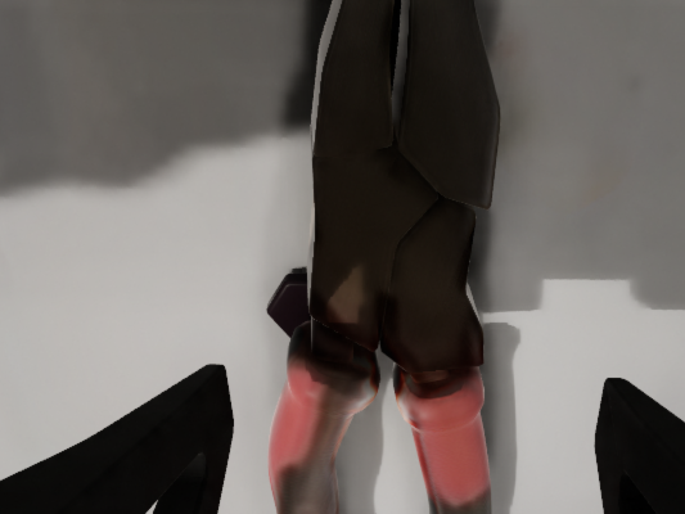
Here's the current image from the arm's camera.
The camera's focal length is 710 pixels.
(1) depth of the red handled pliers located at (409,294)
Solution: 12 centimetres
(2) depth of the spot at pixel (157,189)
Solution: 14 centimetres
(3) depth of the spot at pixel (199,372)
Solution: 11 centimetres
